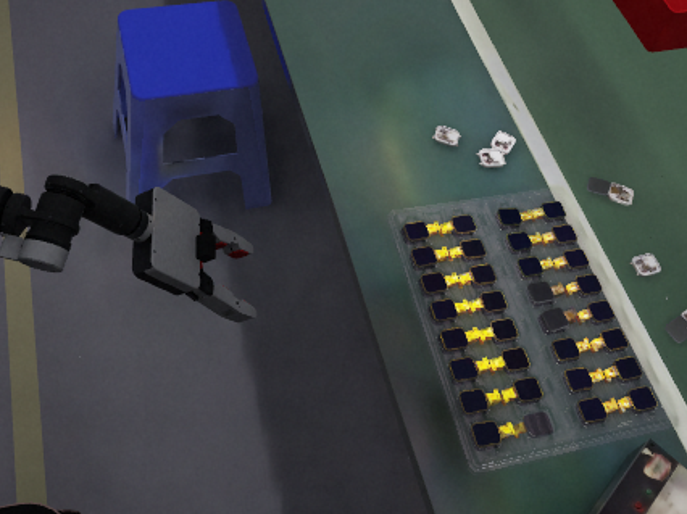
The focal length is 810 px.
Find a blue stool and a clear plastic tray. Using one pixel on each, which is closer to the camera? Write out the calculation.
Blue stool: at (150, 84), depth: about 186.4 cm
Clear plastic tray: at (545, 421), depth: about 119.8 cm
Depths: 119.8 < 186.4
Answer: clear plastic tray
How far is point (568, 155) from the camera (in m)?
1.53
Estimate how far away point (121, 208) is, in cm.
116.4
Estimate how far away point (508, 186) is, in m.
1.47
